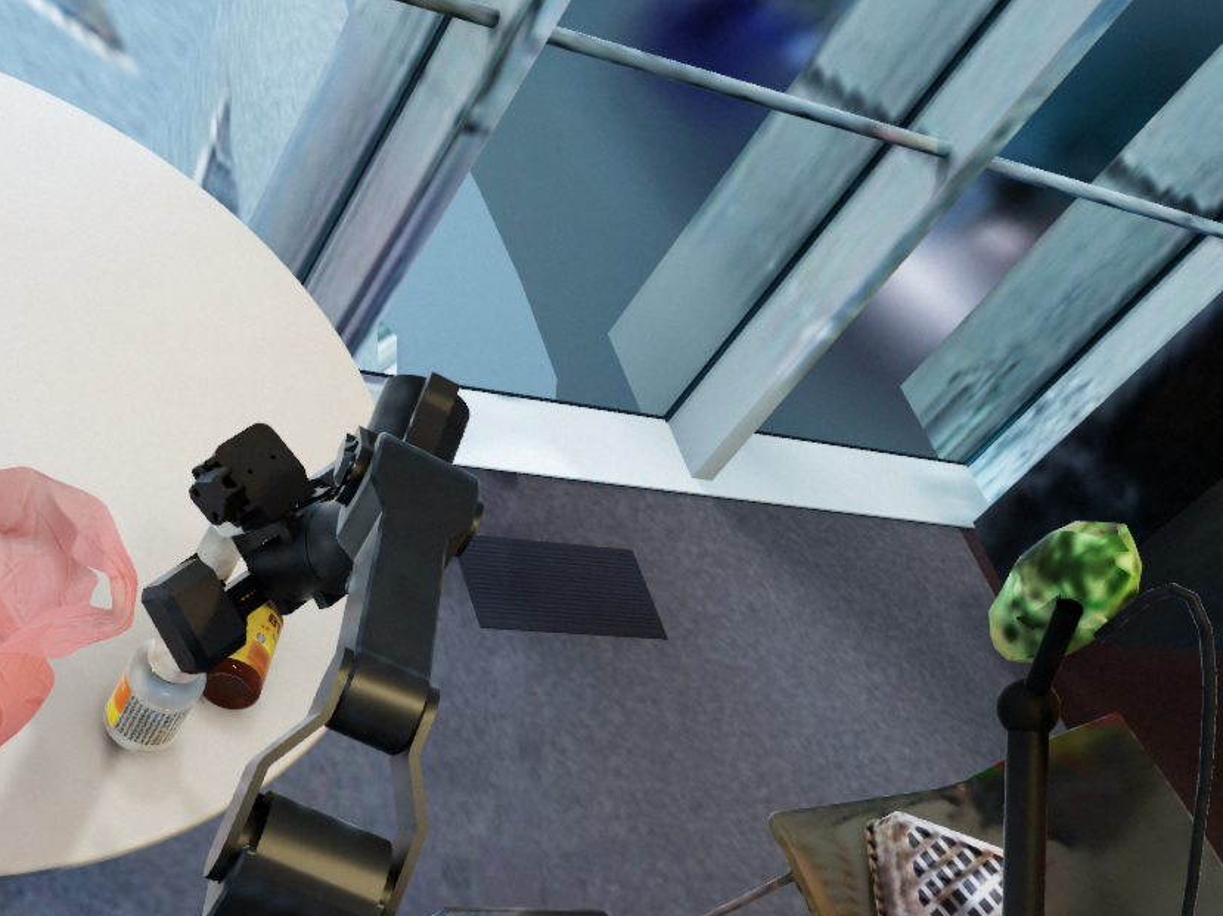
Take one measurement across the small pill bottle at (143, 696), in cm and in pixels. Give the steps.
Real size ~ 5.3 cm
Edges: (119, 682), (183, 721)
Size in the image = sqrt((183 - 119)**2 + (721 - 682)**2) = 75 px
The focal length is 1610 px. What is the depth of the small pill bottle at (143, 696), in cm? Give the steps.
Distance = focal length * real size / size in the image = 1610 * 5.3 / 75 = 113.8 cm
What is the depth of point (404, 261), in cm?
275.5
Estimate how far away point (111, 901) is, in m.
2.296
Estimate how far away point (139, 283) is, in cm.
149.2
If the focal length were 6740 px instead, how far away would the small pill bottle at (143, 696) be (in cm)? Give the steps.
Distance = focal length * real size / size in the image = 6740 * 5.3 / 75 = 476.3 cm
